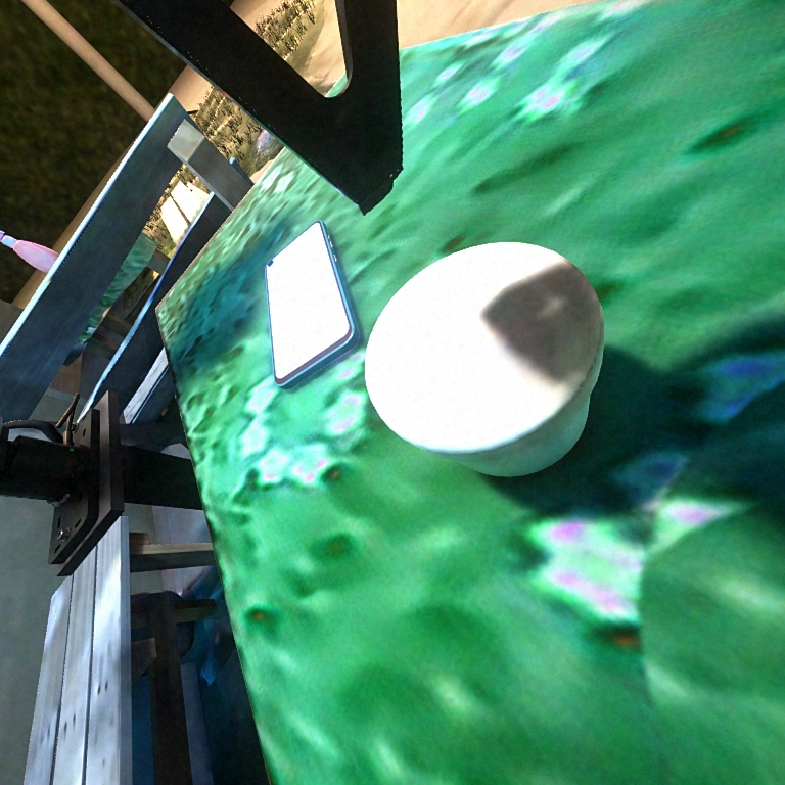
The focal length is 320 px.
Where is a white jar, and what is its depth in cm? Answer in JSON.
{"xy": [532, 319], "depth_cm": 8.9}
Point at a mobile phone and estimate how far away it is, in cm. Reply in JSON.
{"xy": [292, 289], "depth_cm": 27.8}
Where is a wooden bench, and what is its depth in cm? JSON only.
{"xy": [93, 752], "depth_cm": 48.3}
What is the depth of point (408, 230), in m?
0.241
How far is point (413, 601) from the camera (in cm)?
14.0
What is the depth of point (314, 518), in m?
0.185
